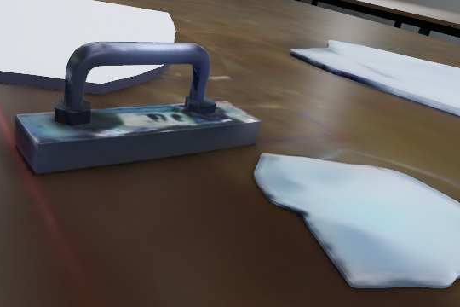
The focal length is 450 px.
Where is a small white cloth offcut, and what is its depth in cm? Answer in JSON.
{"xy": [422, 221], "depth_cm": 29.0}
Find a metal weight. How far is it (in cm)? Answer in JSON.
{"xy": [42, 146], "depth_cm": 27.5}
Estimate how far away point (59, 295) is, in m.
0.195
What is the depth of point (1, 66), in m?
0.429
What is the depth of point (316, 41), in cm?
100.6
